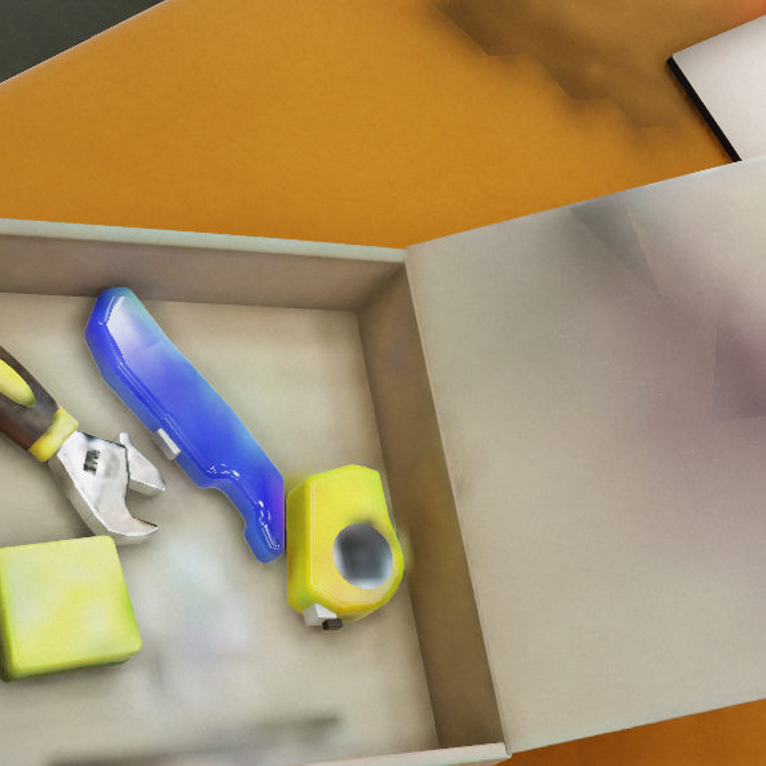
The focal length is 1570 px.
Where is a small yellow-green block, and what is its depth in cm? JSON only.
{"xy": [43, 635], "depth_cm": 62.6}
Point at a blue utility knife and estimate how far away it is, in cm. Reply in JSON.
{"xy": [206, 432], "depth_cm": 70.3}
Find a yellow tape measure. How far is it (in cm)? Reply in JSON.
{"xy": [345, 520], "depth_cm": 71.0}
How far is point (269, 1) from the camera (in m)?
0.898
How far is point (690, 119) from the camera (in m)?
0.988
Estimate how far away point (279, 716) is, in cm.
68.5
